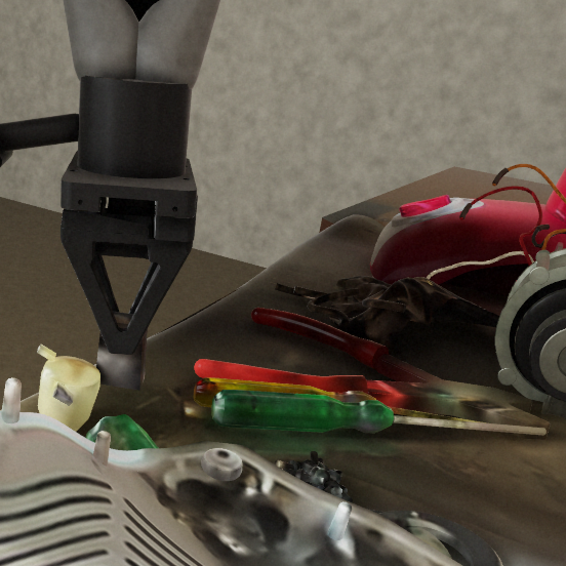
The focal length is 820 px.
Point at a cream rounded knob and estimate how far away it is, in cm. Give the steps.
Location: (69, 377)
Opposite edges: (40, 381), (95, 401)
Size in the image = sqrt((95 - 40)**2 + (401 - 381)**2) = 59 px
True size ~ 3.0 cm
Depth = focal length * true size / size in the image = 820 * 3.0 / 59 = 41.7 cm
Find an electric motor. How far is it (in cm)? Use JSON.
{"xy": [547, 330], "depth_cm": 50.6}
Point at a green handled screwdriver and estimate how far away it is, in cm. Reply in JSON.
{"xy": [255, 412], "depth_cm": 45.6}
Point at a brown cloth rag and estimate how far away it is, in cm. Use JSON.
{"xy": [380, 302], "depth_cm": 60.7}
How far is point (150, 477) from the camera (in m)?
0.311
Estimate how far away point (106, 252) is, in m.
0.430
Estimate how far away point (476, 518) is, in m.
0.409
